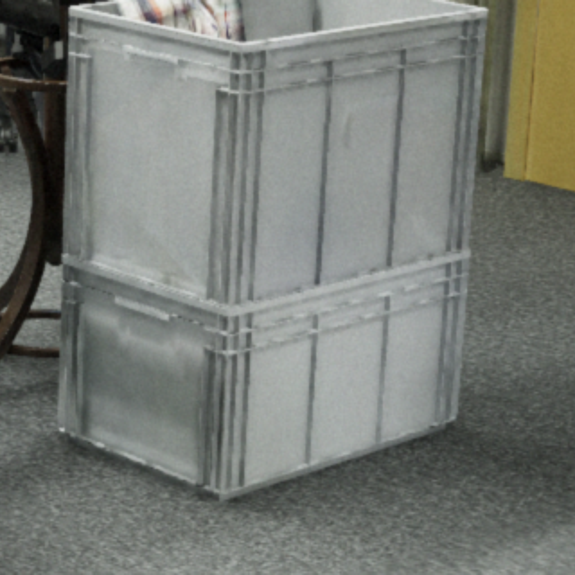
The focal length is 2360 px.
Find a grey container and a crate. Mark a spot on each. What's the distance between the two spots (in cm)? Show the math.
Grey container: at (151, 196), depth ≈ 372.4 cm
Crate: at (243, 396), depth ≈ 371.2 cm
Gap in the image plane ≈ 34.6 cm
Depth gap = 372.4 - 371.2 = 1.2 cm
Distance = √(gap in the image plane² + depth gap²) = √(34.6² + 1.2²) = 34.6 cm
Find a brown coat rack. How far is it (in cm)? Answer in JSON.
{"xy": [15, 291], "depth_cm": 420.2}
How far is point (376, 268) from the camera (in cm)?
387.2
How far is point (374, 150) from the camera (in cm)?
380.4
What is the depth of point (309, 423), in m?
3.835
